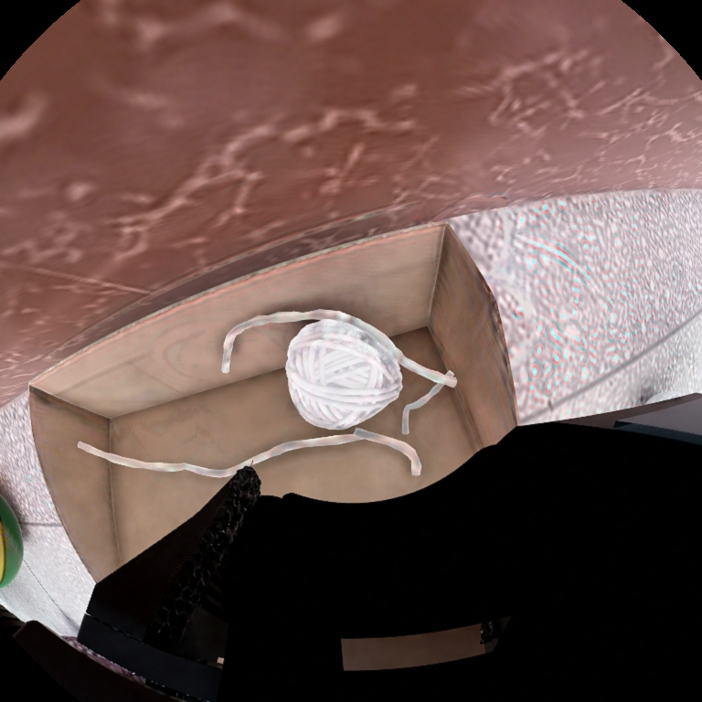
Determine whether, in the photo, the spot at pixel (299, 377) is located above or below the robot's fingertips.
Above
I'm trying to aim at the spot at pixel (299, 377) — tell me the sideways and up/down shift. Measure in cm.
3.3 cm to the left, 0.4 cm up
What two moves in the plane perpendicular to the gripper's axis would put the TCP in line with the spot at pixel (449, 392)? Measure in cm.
6.6 cm to the right, 3.3 cm down
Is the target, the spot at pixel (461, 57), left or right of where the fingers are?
Right
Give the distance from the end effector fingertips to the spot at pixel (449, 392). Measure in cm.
12.1 cm
